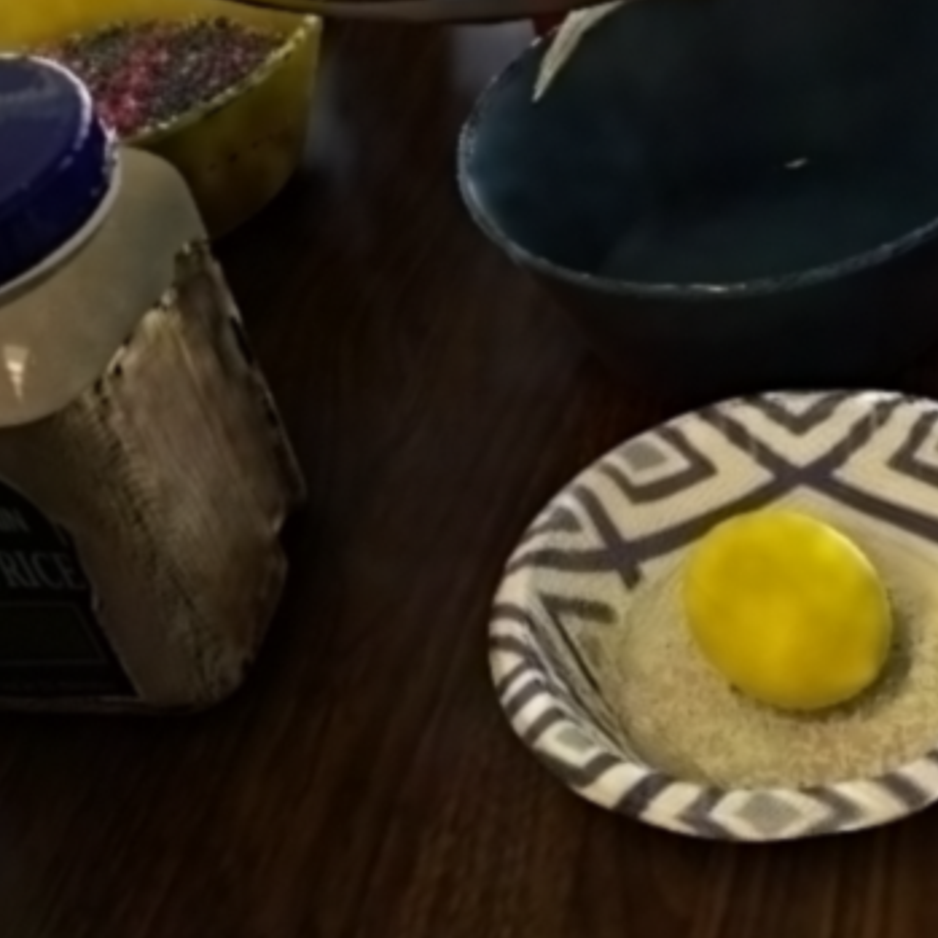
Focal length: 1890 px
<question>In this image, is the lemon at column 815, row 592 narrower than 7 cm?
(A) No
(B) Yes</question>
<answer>B</answer>
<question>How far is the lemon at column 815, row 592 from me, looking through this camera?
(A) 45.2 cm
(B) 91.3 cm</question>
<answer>A</answer>
